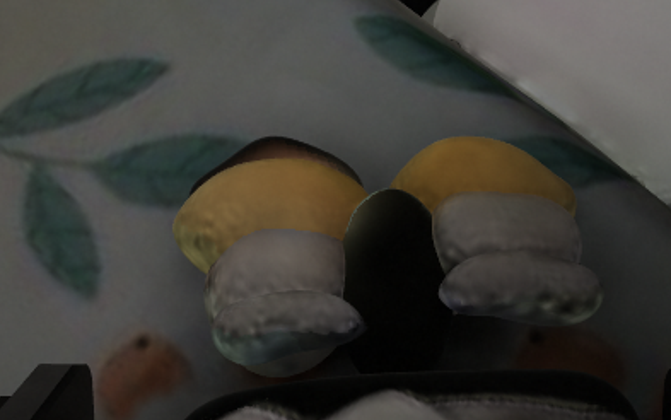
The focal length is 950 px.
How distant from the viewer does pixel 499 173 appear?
0.179m

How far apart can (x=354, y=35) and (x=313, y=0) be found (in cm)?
1.4

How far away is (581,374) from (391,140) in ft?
0.258

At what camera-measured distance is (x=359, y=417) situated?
0.458 feet

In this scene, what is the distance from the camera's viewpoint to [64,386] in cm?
13.2

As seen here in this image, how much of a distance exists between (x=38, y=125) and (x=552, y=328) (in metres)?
0.129

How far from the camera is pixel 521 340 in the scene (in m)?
0.204

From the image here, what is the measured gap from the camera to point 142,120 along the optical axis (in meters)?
0.227

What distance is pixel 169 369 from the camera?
20.9 centimetres

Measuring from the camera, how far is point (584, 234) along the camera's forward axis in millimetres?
209

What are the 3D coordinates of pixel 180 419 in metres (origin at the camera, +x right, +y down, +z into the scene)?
(-0.033, 0.045, 0.205)

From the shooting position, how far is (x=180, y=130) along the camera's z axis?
224 millimetres

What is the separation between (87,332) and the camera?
0.699ft

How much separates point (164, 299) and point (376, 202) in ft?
0.204

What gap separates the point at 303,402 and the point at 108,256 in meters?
0.088

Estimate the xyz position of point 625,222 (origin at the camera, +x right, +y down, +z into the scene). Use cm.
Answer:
(6.3, 0.3, 21.0)

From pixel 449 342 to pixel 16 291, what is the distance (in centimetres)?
9.8

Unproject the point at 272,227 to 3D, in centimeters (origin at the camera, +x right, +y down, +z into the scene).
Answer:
(-1.1, 0.3, 17.3)
